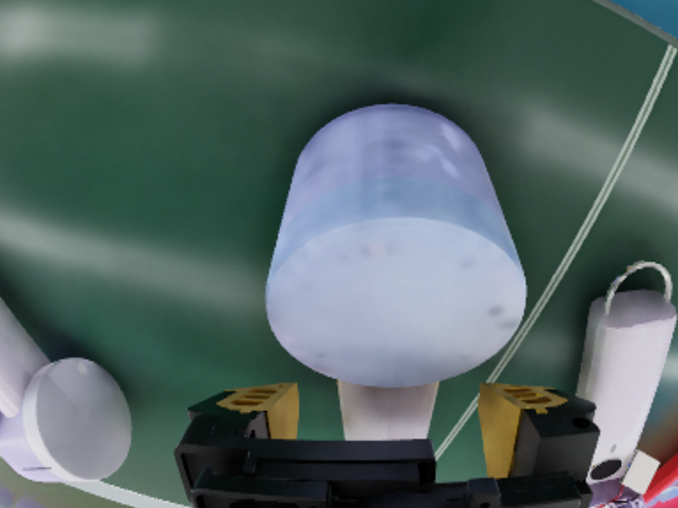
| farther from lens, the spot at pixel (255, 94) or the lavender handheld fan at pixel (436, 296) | The spot at pixel (255, 94) |
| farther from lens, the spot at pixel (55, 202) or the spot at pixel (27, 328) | The spot at pixel (27, 328) |
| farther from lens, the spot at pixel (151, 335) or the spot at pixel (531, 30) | The spot at pixel (151, 335) |
